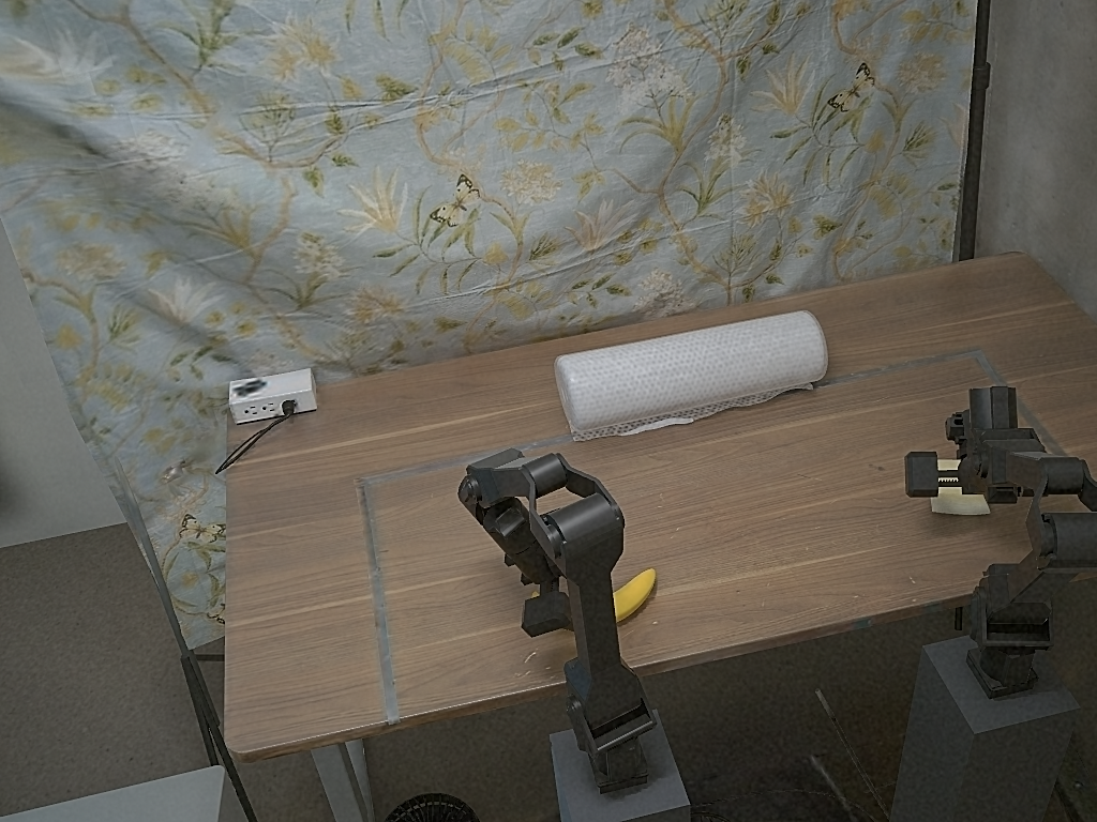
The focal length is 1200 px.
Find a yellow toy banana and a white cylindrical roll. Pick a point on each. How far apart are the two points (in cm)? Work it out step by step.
Yellow toy banana: at (632, 592), depth ≈ 162.3 cm
White cylindrical roll: at (603, 384), depth ≈ 186.5 cm
Difference across the image ≈ 28.8 cm
Depth difference = 186.5 − 162.3 = 24.2 cm
Distance = √(difference across the image² + depth difference²) = √(28.8² + 24.2²) = 37.6 cm
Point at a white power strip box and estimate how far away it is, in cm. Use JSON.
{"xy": [295, 391], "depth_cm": 200.1}
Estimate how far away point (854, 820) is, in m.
2.324
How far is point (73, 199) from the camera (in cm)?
172.8
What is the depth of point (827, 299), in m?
2.157
